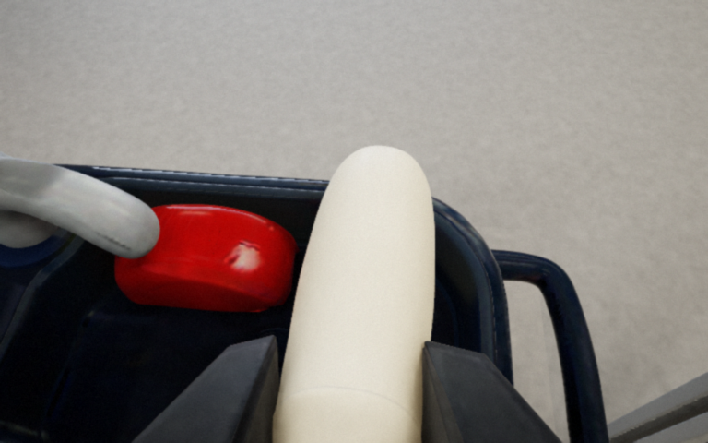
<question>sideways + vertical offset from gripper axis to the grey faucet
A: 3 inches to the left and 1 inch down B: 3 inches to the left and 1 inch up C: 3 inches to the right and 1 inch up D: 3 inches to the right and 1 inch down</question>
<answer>B</answer>
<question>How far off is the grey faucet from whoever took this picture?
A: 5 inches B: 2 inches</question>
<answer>A</answer>
